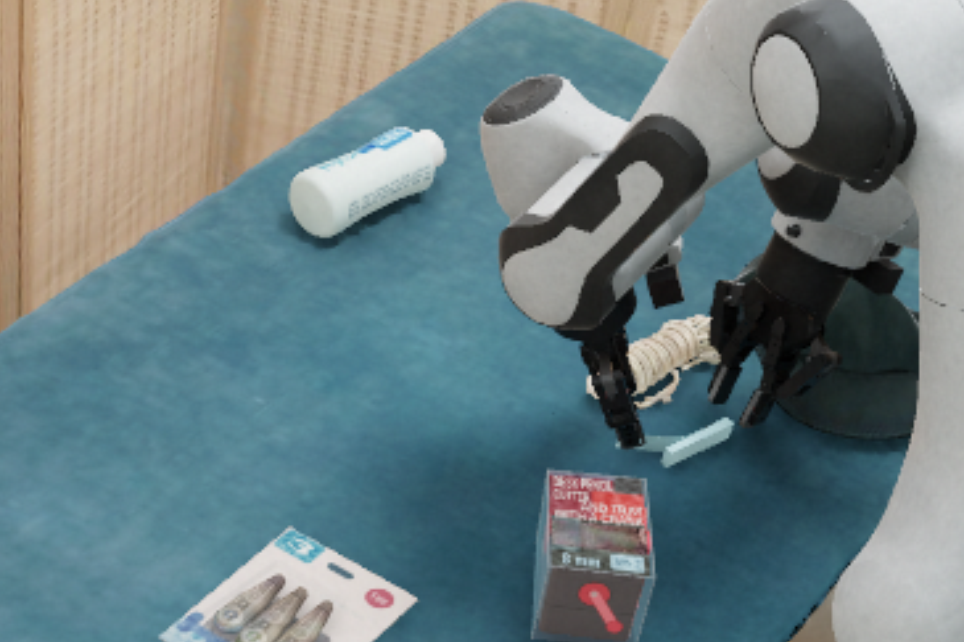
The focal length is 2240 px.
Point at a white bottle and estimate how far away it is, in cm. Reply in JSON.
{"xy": [360, 178], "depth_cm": 214.6}
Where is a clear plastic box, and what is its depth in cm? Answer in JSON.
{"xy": [577, 516], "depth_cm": 177.3}
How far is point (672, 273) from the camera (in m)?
1.800
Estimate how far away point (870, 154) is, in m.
1.303
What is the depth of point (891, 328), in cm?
206.5
